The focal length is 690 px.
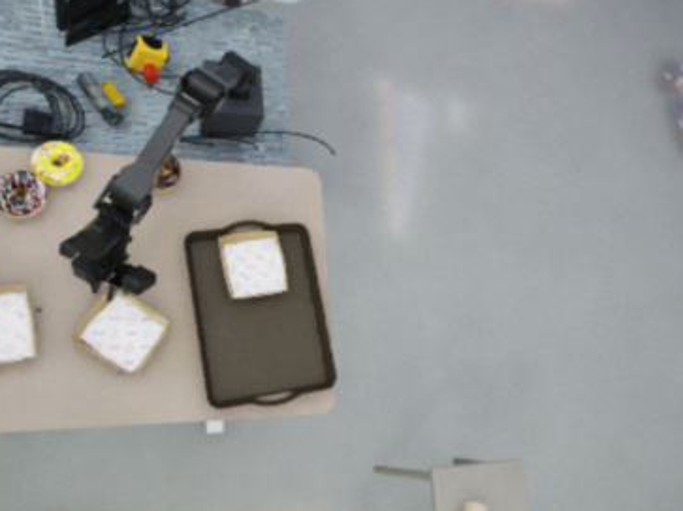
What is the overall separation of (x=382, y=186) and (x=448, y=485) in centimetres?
124.1

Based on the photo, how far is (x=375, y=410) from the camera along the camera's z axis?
251.9 centimetres

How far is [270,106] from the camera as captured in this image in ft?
6.12

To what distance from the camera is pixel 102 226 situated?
4.011 feet

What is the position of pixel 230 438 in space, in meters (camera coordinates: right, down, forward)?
(-0.371, 0.616, 2.332)

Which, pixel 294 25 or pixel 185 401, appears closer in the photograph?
pixel 185 401

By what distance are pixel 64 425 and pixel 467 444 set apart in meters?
1.64

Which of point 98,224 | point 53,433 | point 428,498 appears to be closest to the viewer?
point 98,224

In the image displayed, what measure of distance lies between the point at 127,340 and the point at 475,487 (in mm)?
1171

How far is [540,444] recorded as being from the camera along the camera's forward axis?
269.1 cm

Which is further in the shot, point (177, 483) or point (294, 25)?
point (294, 25)

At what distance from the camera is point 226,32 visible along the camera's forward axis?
1887 mm

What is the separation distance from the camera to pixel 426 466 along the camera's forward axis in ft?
8.26

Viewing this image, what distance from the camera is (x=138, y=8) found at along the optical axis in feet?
5.99

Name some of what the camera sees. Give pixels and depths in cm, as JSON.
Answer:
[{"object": "dark brown tray", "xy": [296, 357], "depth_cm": 155.0}, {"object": "white printed liner", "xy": [121, 322], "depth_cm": 145.4}, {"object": "power brick", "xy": [36, 126], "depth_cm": 163.1}, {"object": "yellow donut", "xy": [70, 166], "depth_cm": 148.9}, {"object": "brown cardboard box", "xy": [160, 322], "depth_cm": 146.8}]

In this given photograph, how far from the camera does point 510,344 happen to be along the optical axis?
2.78 m

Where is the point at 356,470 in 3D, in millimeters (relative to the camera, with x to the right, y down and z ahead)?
(54, 761, 2433)

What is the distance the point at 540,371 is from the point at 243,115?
1.72 m
